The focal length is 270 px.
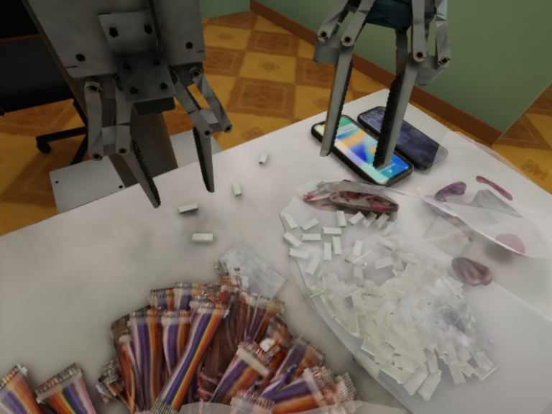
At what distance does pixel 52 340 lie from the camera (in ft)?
0.750

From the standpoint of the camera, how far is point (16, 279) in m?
0.256

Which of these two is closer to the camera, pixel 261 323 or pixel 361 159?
pixel 261 323

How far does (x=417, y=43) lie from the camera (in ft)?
0.662

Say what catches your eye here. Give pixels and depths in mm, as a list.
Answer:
- multicoloured wire strip (184,376): 177 mm

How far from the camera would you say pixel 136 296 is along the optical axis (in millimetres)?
255

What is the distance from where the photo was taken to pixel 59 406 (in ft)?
0.645

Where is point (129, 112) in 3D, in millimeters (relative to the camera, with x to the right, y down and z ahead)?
(-104, -67, 192)

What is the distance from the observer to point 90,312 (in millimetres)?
244

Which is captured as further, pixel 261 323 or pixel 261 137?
pixel 261 137

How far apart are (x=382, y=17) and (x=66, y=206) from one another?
954 mm

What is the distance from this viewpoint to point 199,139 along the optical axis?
0.241 meters

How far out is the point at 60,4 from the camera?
0.134 m

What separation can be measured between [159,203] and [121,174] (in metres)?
0.449

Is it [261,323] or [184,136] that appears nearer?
[261,323]

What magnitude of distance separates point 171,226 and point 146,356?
0.440ft

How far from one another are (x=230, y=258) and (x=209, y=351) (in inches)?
3.55

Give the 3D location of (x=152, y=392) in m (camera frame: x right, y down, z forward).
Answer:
(-0.089, 0.134, 0.195)
